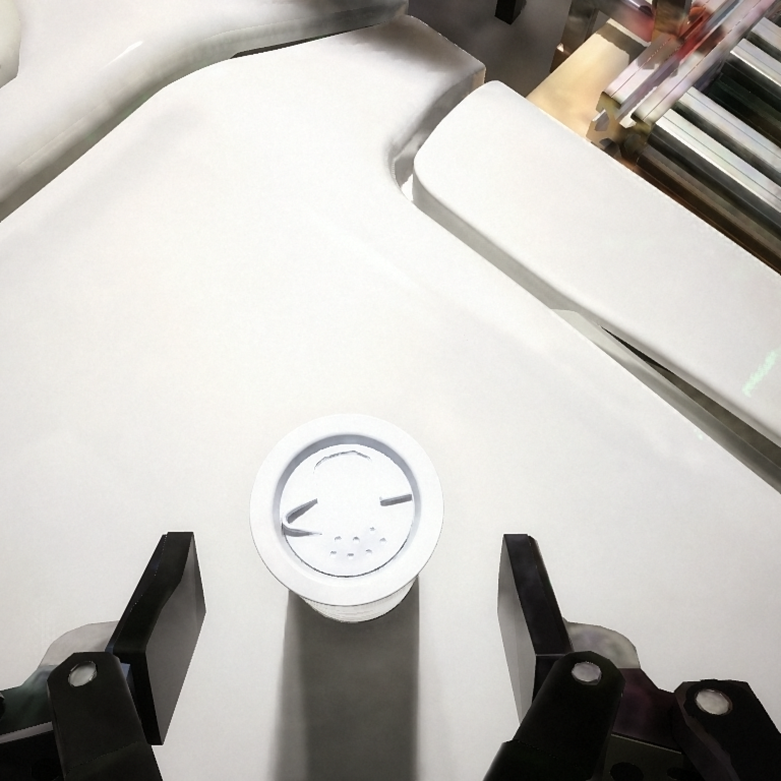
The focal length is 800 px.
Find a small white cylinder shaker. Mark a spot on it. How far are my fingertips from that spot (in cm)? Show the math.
Where the fingertips would meet: at (352, 552), depth ≈ 18.1 cm
Small white cylinder shaker: at (325, 520), depth ≈ 17.0 cm
Ahead = object depth − fingertip depth = 17.0 − 18.1 = -1.1 cm
Right of the fingertips ≈ -0.5 cm
Down from the fingertips ≈ -0.9 cm
Straight-line distance = √(ahead² + right² + down²) = √((-1.1)² + (-0.5)² + (-0.9)²) = 1.5 cm
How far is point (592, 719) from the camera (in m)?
0.120
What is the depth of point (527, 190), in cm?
33.9
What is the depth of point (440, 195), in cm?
31.4
